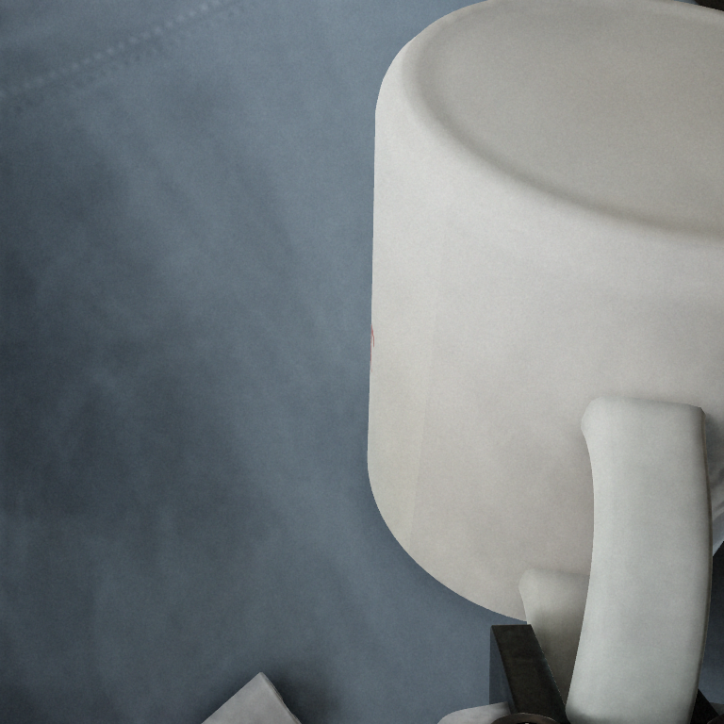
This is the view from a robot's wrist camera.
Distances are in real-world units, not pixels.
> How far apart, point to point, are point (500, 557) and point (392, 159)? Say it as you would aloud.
Eight centimetres.
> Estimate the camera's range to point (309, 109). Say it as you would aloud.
Twenty-nine centimetres.
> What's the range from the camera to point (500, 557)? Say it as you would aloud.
Seventeen centimetres.
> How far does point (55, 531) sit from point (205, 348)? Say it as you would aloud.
Seven centimetres.
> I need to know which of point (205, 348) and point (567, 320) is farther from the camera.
Point (205, 348).
